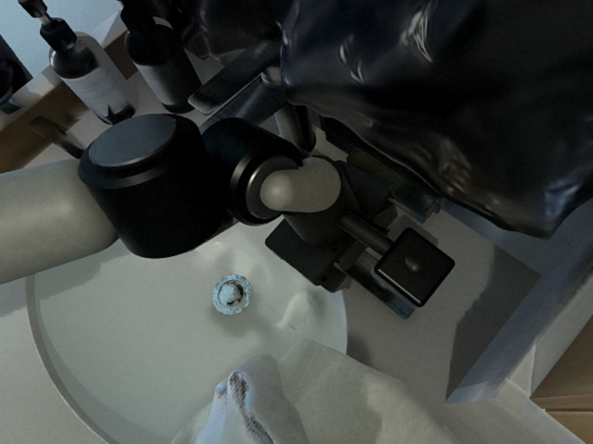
Seen from the camera, which is farther off, the chrome tap lever @ (214,90) or the dark pump bottle @ (85,77)?
the dark pump bottle
Estimate how far the dark pump bottle @ (85,77) lies from the chrome tap lever @ (214,90) in the physical scene. (in centimeters)
about 22.8 centimeters
Checking: how far is the point at (43,53) from my camera right now (centimeters)?
about 80.4 centimeters
Which has the larger depth value, the point at (266,380) or the point at (157,42)?
the point at (157,42)
